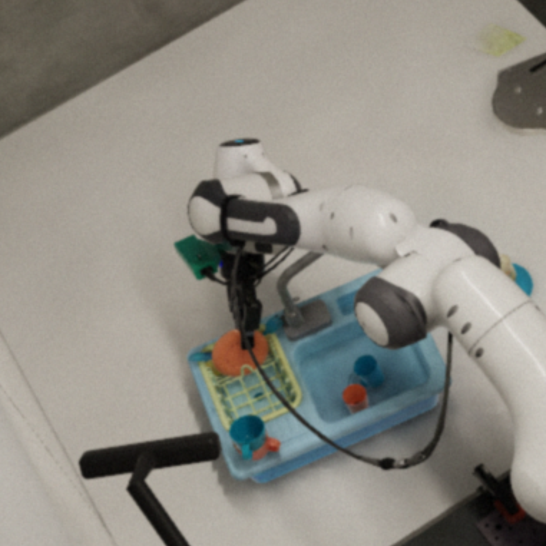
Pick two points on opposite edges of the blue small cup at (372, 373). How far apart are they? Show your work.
Physical span ≈ 5.8 cm
Opposite edges: (358, 359), (382, 383)
Apparent span = sqrt((382 - 358)^2 + (383 - 359)^2) = 34 px
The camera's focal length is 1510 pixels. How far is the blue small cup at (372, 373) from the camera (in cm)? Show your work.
Depth = focal length * physical span / apparent span = 1510 * 5.8 / 34 = 257.6 cm
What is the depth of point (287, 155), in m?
2.923
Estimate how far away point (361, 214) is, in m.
2.070
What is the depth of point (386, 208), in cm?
206.0
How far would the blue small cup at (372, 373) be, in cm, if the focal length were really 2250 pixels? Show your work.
Depth = focal length * physical span / apparent span = 2250 * 5.8 / 34 = 383.8 cm
